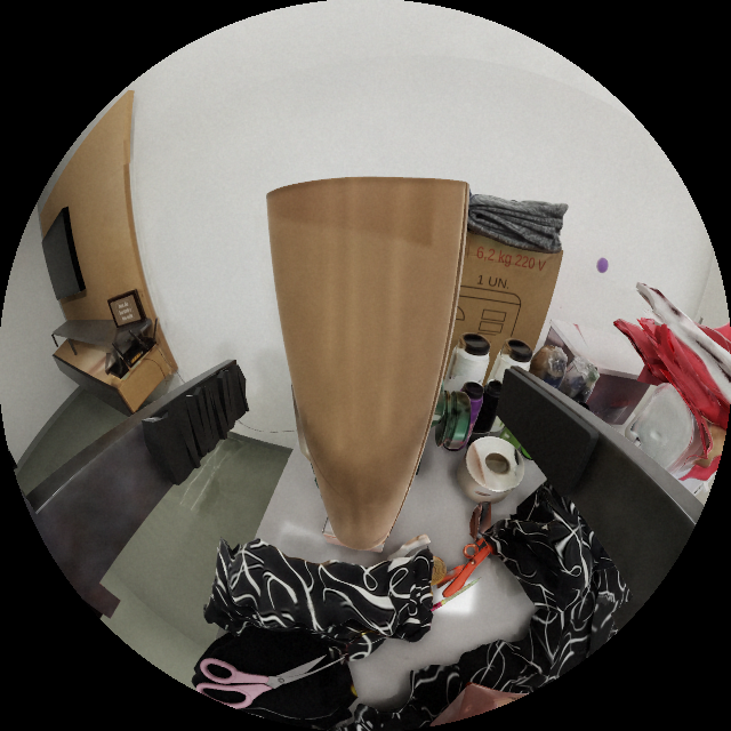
If I'm looking through this camera, how far away is the spot at <514, 533>?
[A] 0.233 m
[B] 0.082 m
[C] 0.049 m
[D] 0.139 m
[A] 0.233 m
How far away does the folded red fabric @ <647, 346> sit from the point where this was shot?
[A] 0.214 m
[B] 0.114 m
[C] 0.402 m
[A] 0.214 m
What's the 3D distance the white roll @ <488, 471> to the spot at <514, 533>?
[A] 0.025 m
[B] 0.106 m
[C] 0.218 m
[D] 0.051 m
[B] 0.106 m
how far apart the red santa hat @ <642, 292> and the brown cardboard tube @ <342, 266>
[A] 0.228 m
[B] 0.477 m
[B] 0.477 m
What's the 3D distance the folded grey cloth @ <506, 222> to the folded red fabric @ <647, 346>?
[A] 0.209 m
[B] 0.430 m
[C] 0.300 m
[C] 0.300 m
Report the depth value at the white roll @ <488, 471>.
[A] 0.644 m
[B] 0.320 m
[B] 0.320 m
Depth to the spot at <314, 611>, please.
[A] 0.273 m
[B] 0.065 m
[C] 0.105 m
[D] 0.169 m
[D] 0.169 m
